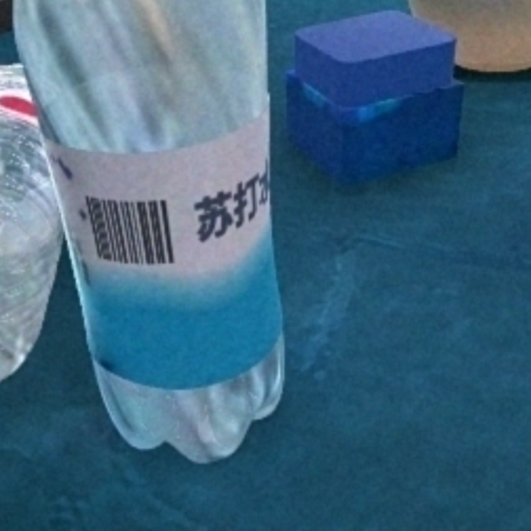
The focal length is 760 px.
From the image, the width of the blue block at (397,83) is estimated at 8.4 centimetres.
The photo places the blue block at (397,83) at a depth of 34.1 centimetres.
Measured from the camera, the small clear water bottle at (142,224) is 17.5 centimetres away.
